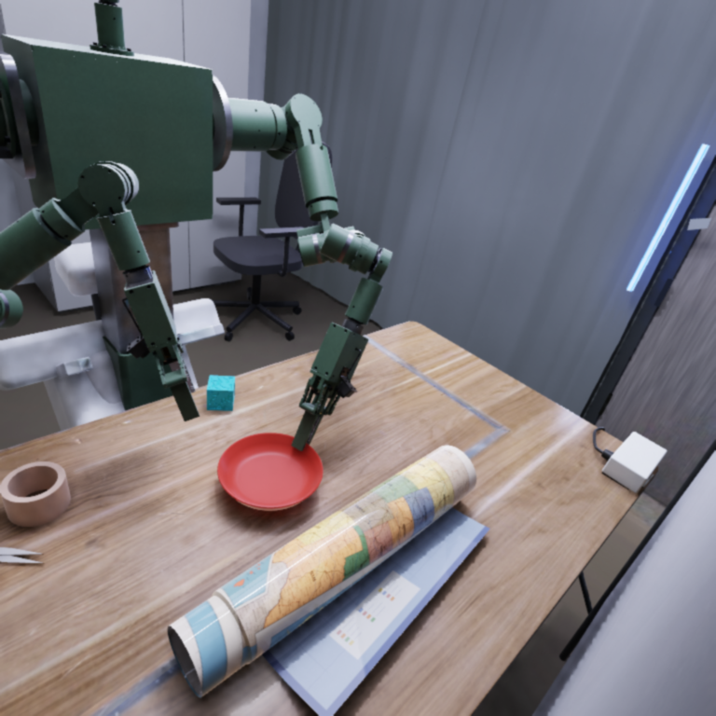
Operator: What's the distance to the rolled map at (385, 566) from the camera position (m)? No need to be exact.
Robot: Maybe 0.71 meters.
Operator: How much distance lies between the red plate at (272, 463) and the white box at (626, 462), point to point (m)? No need to be exact.
Robot: Best guess: 0.69 meters.
Operator: Report the depth value at the spot at pixel (168, 407). Use m. No need to be exact.
Robot: It's 0.93 meters away.
Operator: closest to cam between the red plate at (272, 463) and the spot at pixel (414, 411)?
Robot: That's the red plate at (272, 463).
